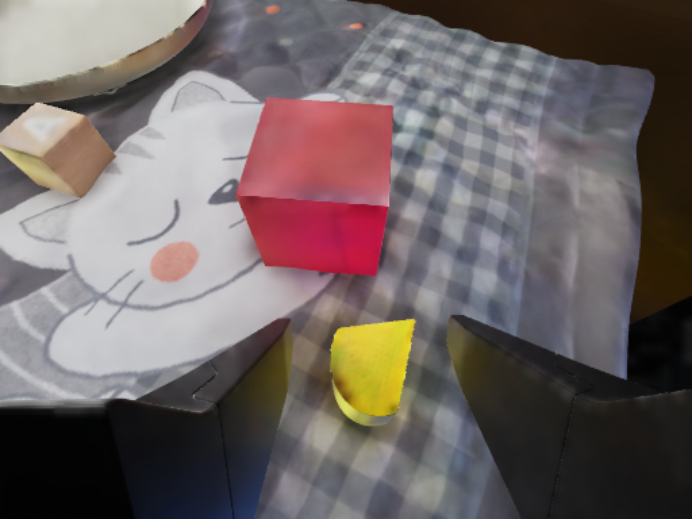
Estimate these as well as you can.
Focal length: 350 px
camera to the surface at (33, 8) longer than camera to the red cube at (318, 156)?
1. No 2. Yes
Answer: 2. Yes
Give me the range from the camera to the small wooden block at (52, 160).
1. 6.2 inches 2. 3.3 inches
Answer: 1. 6.2 inches
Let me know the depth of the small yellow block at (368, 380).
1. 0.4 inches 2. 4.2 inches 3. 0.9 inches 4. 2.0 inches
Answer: 2. 4.2 inches
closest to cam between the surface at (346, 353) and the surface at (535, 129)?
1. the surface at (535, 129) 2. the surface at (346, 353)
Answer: 2. the surface at (346, 353)
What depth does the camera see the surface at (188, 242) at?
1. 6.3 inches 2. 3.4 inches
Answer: 1. 6.3 inches
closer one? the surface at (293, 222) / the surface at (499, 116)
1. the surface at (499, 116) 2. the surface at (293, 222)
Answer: 2. the surface at (293, 222)
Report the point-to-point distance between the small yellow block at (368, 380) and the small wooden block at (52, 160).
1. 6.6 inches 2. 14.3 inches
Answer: 1. 6.6 inches
